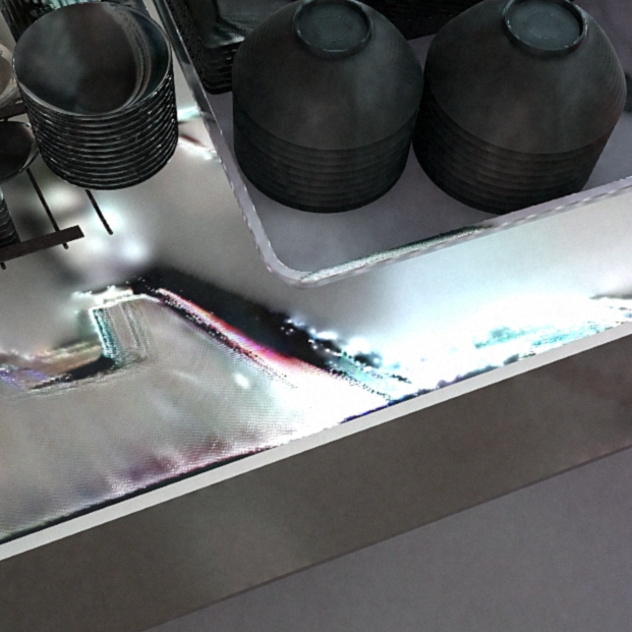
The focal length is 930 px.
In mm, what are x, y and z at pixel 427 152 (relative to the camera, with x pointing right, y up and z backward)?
(112, 164, -931)

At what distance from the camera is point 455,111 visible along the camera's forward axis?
33.71 inches

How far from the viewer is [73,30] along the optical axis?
0.843 m

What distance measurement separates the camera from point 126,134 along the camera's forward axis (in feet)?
2.776

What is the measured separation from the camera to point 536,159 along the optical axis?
2.802 ft

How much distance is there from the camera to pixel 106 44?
85.1 cm

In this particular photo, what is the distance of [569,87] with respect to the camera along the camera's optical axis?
826mm

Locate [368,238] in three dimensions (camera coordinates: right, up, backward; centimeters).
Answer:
(5.1, 7.5, -90.7)

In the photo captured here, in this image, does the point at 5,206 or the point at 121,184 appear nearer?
the point at 5,206

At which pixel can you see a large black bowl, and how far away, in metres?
[362,77], 0.817 metres

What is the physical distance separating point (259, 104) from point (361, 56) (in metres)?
0.101

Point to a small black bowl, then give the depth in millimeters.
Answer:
[98,55], 853 millimeters

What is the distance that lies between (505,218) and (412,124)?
0.124 m

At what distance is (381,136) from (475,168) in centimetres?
10.5

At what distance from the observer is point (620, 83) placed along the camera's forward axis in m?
0.869

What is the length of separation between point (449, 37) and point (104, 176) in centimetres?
34.9

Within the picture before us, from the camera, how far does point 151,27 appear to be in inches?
32.83

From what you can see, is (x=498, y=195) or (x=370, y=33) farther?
(x=498, y=195)

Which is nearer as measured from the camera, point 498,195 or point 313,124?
point 313,124
